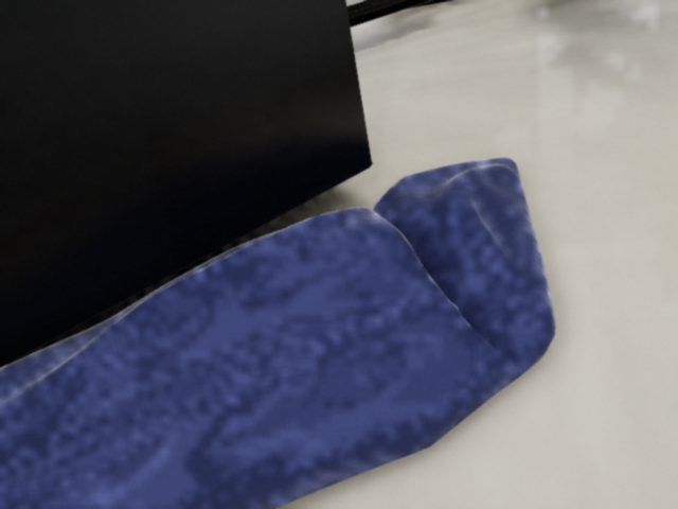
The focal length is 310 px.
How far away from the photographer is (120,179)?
0.298 feet

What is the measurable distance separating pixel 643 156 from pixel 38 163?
0.737ft

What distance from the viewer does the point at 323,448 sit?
0.215 ft

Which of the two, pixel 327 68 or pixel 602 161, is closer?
pixel 327 68

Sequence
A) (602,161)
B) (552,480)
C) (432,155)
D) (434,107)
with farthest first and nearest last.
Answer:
(434,107) > (432,155) > (602,161) > (552,480)

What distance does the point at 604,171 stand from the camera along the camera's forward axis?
13.7 cm

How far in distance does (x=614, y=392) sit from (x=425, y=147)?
0.151 metres

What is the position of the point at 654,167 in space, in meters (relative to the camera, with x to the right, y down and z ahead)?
(0.136, -0.038, 0.132)

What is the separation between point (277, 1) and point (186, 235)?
80mm

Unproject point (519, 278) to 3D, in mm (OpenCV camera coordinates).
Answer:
(49, 6, 83)

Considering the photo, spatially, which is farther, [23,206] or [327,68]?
[327,68]

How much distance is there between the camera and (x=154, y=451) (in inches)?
2.50

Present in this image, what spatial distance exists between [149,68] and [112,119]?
1.7 centimetres

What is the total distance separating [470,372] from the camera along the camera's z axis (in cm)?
7.3

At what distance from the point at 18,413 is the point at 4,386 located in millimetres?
16

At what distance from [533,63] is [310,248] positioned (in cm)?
28.8

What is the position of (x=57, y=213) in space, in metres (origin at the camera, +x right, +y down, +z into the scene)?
(-0.079, -0.012, 0.087)

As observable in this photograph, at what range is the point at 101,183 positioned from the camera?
0.292 ft

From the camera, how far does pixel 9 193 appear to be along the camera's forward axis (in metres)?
0.079

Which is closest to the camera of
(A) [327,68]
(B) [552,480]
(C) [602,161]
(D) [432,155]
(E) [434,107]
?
(B) [552,480]

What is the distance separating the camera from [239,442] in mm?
64

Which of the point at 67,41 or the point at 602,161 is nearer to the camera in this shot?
the point at 67,41

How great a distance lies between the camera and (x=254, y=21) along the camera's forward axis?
0.300 feet
